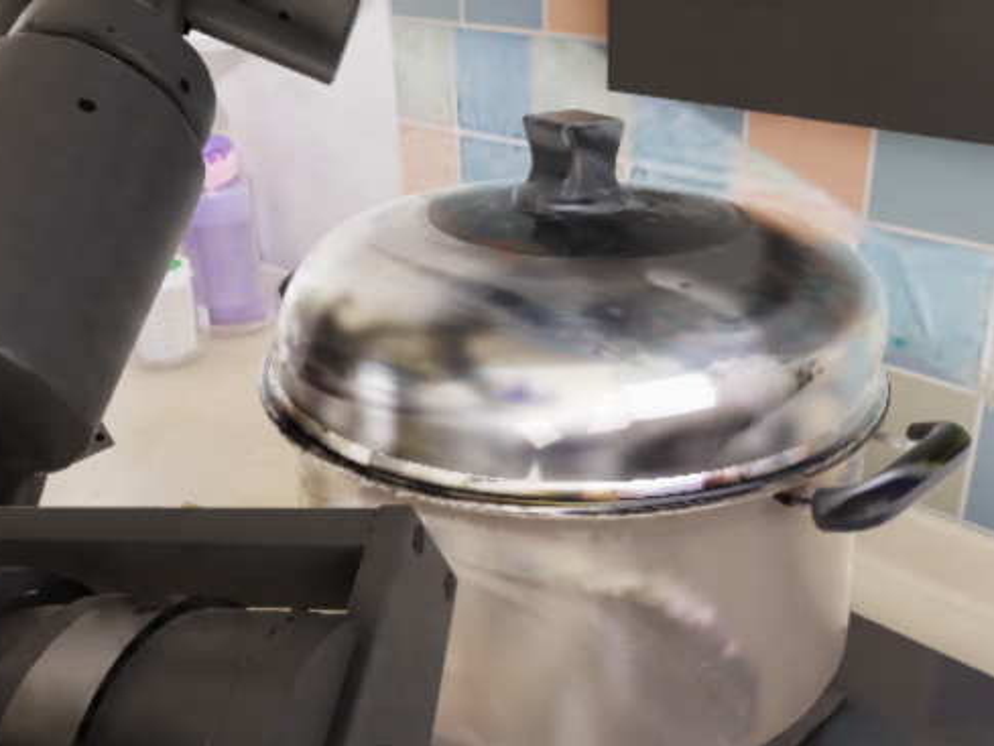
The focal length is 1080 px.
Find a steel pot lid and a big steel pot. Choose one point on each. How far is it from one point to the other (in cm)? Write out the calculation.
Steel pot lid: pixel (749, 370), depth ≈ 41.0 cm
Big steel pot: pixel (586, 602), depth ≈ 43.8 cm
Offset in the image plane ≈ 11.1 cm
Depth offset = 43.8 − 41.0 = 2.8 cm
Straight-line distance = √(offset in the image plane² + depth offset²) = √(11.1² + 2.8²) = 11.4 cm
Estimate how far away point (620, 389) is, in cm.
39.8
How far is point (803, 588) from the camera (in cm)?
48.1
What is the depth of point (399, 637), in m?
0.178
